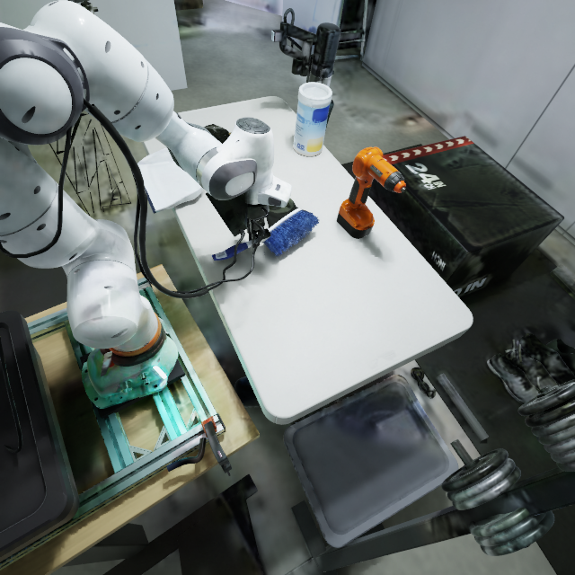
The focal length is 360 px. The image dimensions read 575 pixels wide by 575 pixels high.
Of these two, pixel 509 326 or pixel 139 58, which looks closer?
pixel 139 58

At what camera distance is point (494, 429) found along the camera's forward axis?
164.4cm

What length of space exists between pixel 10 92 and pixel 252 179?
452 millimetres

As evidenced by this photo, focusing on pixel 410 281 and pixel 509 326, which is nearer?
pixel 410 281

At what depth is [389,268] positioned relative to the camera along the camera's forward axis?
40.27 inches

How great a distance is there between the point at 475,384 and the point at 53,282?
2.254 m

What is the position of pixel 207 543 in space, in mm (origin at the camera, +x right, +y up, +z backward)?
(-278, -894, -1247)

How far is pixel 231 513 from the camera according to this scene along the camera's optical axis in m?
1.303

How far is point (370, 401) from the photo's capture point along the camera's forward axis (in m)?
1.418

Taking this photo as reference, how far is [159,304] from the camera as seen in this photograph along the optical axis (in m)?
1.011

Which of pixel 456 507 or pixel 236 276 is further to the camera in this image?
pixel 236 276

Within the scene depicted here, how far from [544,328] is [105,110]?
229.8 centimetres

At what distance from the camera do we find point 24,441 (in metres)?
0.660

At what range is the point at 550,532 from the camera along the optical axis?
1.427m

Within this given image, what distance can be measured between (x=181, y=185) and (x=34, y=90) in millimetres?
827

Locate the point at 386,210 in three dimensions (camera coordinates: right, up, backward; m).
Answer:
(0.563, 0.436, -2.022)

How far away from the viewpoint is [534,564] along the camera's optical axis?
4.498 feet

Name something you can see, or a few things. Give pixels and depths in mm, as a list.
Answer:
- wipes canister [309,137]: 1228 mm
- weight plates [473,481]: 719 mm
- hand drill [384,173]: 880 mm
- training shoe [522,387]: 1699 mm
- storage bin [342,460]: 1289 mm
